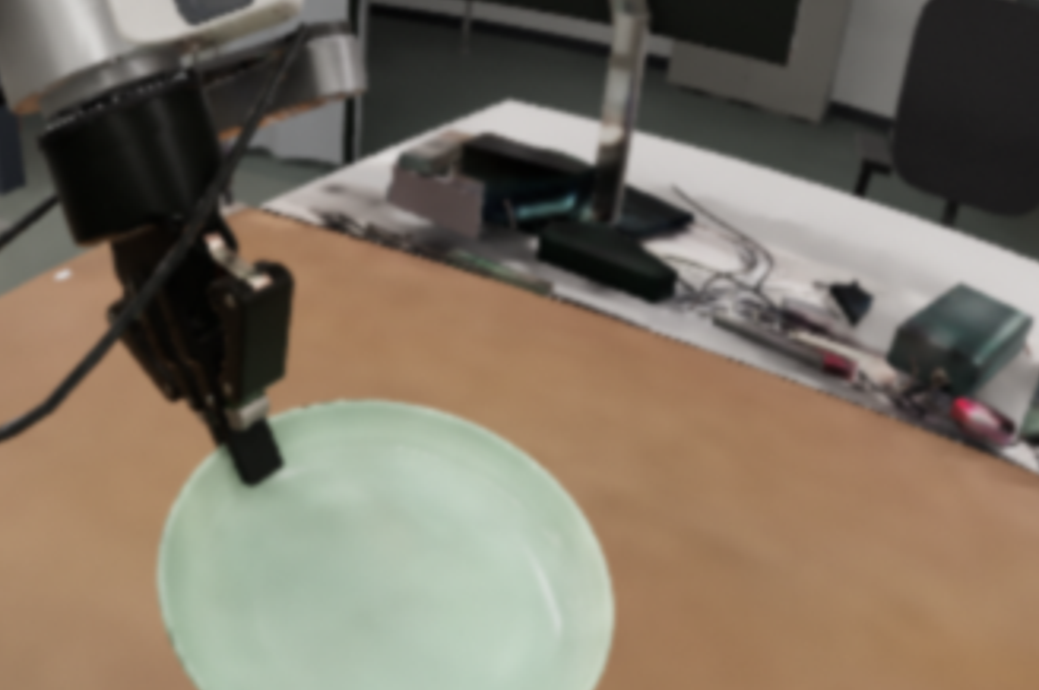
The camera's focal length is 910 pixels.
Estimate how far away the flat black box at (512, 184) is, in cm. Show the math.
True span: about 18.6 cm
Edges: (462, 171), (592, 205)
Span in the image = sqrt((592 - 462)^2 + (205 - 171)^2) = 134 px
Depth = focal length * true span / span in the image = 910 * 18.6 / 134 = 126.3 cm
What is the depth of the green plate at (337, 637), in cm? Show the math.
True span: about 19.4 cm
Edges: (158, 593), (611, 593)
Span in the image = 611 - 158 = 453 px
Depth = focal length * true span / span in the image = 910 * 19.4 / 453 = 39.0 cm
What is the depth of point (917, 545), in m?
0.773
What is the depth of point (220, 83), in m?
0.397
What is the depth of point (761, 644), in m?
0.666
